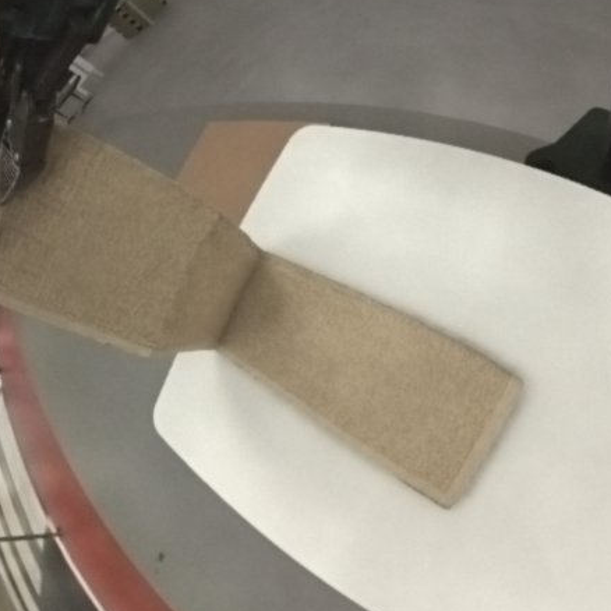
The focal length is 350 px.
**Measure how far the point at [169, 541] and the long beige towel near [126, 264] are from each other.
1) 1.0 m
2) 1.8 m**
2

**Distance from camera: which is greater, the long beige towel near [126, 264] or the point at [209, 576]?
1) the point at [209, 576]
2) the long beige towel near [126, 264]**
1

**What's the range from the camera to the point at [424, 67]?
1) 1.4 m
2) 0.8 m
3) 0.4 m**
1

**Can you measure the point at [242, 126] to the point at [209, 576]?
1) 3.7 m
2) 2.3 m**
2

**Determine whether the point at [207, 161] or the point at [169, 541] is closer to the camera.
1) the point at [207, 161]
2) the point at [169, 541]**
2

